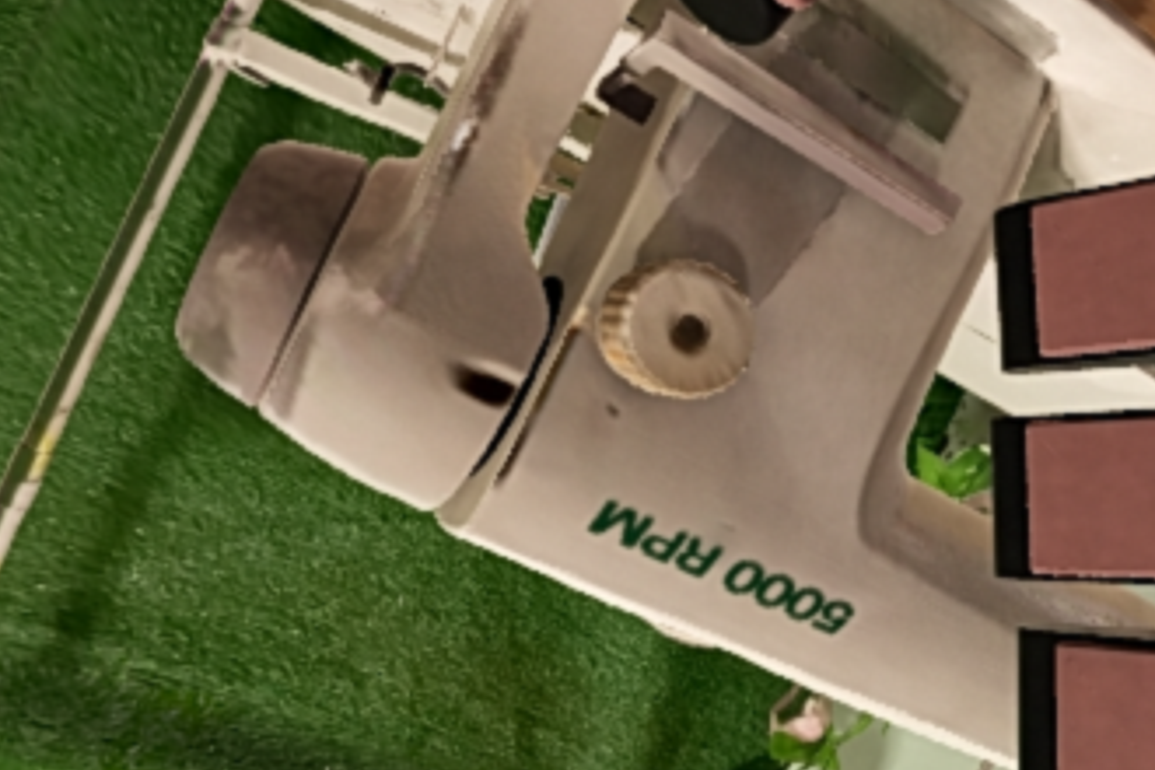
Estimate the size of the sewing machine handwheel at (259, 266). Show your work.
True size ≈ 7.4 cm
Opposite edges: (206, 377), (317, 147)
Apparent size = √((317 − 206)² + (377 − 147)²) = 255 px
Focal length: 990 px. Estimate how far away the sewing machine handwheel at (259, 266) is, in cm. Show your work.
Distance = focal length × true size ÷ apparent size = 990 × 7.4 ÷ 255 = 28.7 cm
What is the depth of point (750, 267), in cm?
29.9
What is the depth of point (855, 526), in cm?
32.8
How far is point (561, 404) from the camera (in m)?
0.288
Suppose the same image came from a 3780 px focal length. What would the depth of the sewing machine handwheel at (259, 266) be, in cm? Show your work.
Distance = focal length × true size ÷ apparent size = 3780 × 7.4 ÷ 255 = 109.7 cm
